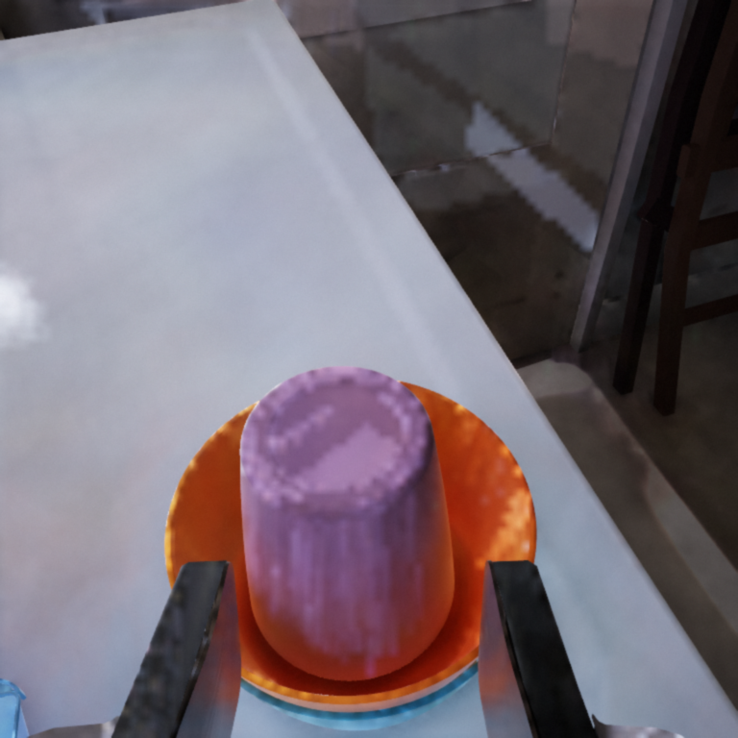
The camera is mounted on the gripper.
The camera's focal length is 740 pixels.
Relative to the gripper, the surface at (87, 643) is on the left.
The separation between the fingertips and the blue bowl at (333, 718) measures 0.12 m.
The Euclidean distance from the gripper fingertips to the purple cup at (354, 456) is 0.10 m.
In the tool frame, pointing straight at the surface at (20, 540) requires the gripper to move down.
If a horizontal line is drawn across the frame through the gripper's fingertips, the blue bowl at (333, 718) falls below it.
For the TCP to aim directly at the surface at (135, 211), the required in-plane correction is 0.15 m left and 0.01 m up.
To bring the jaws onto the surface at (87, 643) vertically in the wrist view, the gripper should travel 0.12 m down.
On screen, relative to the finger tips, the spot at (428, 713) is lower.
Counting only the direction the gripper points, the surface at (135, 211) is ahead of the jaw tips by 0.39 m.
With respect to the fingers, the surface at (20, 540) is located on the left.
